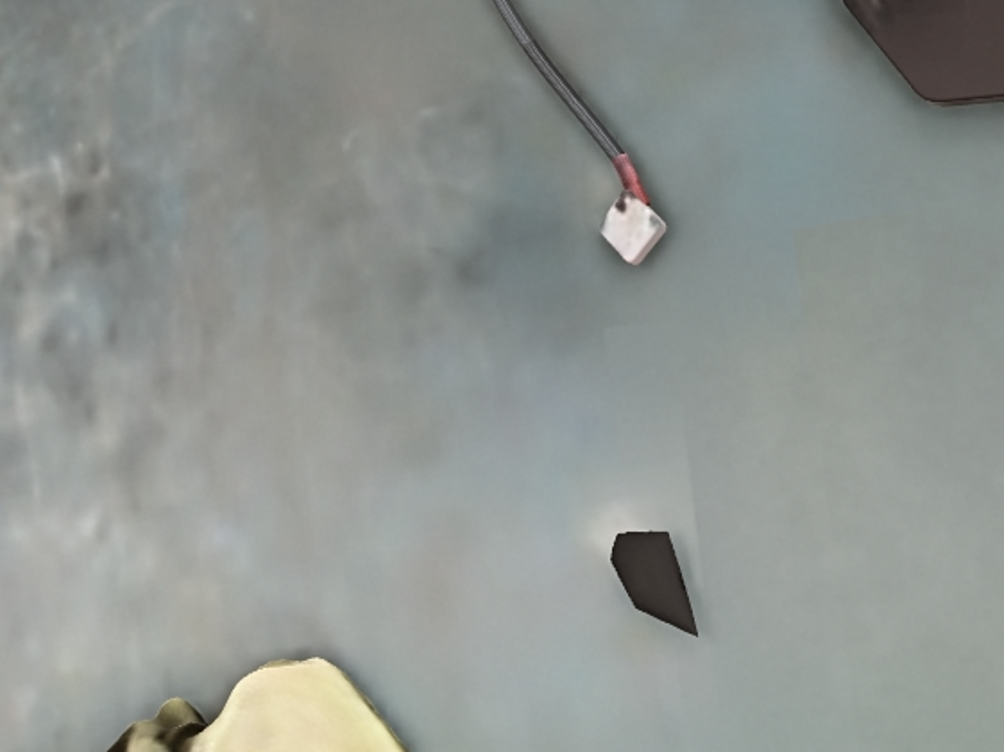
Q: Distance of the small white connector from the lens in metres? Answer in JSON.
A: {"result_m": 1.86}
Q: How wide does the hand have to open to take the small white connector in metres? Answer in JSON.
A: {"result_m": 0.03}
